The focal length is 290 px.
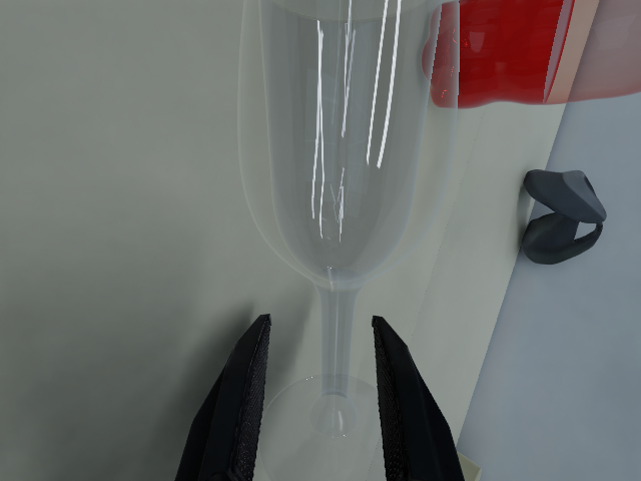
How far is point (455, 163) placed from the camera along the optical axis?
25.8 centimetres

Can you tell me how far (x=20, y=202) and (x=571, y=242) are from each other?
1.997 ft

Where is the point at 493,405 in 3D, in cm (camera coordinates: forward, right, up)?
(57.2, 33.6, -32.0)

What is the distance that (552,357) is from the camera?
1.737 feet

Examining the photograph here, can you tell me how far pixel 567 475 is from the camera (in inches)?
19.27

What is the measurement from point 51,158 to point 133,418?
0.09m

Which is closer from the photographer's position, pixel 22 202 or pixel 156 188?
pixel 22 202

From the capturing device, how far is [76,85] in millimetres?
75

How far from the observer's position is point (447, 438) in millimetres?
80

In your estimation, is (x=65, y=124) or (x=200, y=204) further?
(x=200, y=204)

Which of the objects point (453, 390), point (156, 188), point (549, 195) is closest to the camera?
point (156, 188)

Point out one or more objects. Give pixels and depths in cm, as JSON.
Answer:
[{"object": "gray glasses case", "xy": [539, 241], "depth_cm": 50.1}]

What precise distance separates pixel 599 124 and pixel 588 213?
0.874 ft

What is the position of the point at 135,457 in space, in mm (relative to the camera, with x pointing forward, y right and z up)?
(110, -69, -81)

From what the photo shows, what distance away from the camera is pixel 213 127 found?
0.10 metres

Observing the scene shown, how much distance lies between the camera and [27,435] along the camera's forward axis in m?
0.09

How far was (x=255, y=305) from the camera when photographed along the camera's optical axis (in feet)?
0.44

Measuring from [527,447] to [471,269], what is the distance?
1.356ft
